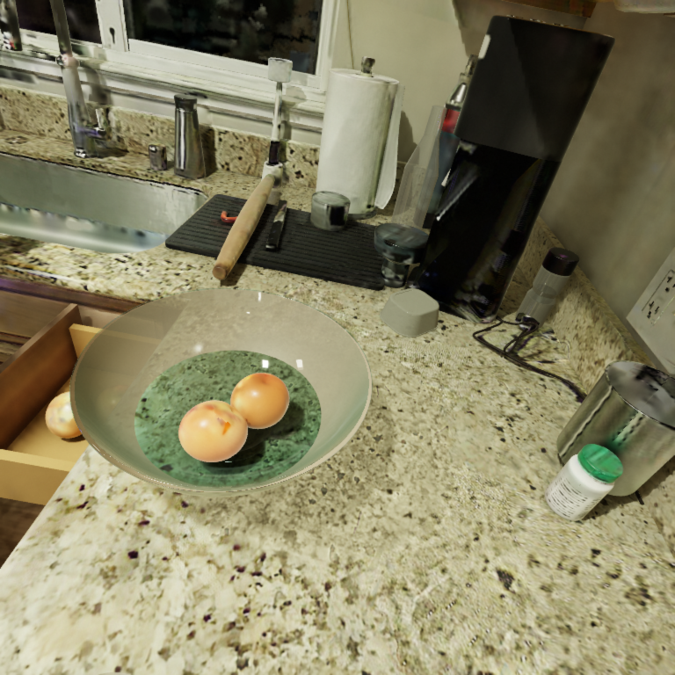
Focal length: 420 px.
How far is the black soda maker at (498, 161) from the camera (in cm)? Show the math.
True span ≈ 14.9 cm
Opposite edges: (458, 144), (551, 184)
Apparent span = sqrt((551 - 458)^2 + (184 - 144)^2) = 101 px
Distance from the camera = focal length * true span / apparent span = 420 * 14.9 / 101 = 62.0 cm
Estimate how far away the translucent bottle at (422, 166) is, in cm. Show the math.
True span ≈ 6.9 cm
Opposite edges: (407, 162), (438, 170)
Apparent span = sqrt((438 - 407)^2 + (170 - 162)^2) = 32 px
Distance from the camera = focal length * true span / apparent span = 420 * 6.9 / 32 = 90.6 cm
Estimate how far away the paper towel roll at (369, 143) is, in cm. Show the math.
True span ≈ 18.0 cm
Opposite edges: (320, 138), (398, 146)
Apparent span = sqrt((398 - 320)^2 + (146 - 138)^2) = 78 px
Distance from the camera = focal length * true span / apparent span = 420 * 18.0 / 78 = 96.9 cm
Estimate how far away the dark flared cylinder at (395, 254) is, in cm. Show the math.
True span ≈ 8.2 cm
Opposite edges: (375, 248), (418, 262)
Apparent span = sqrt((418 - 375)^2 + (262 - 248)^2) = 45 px
Distance from the camera = focal length * true span / apparent span = 420 * 8.2 / 45 = 76.5 cm
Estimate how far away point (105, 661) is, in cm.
31.0
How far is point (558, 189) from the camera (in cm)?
90.4
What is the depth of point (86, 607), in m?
0.334
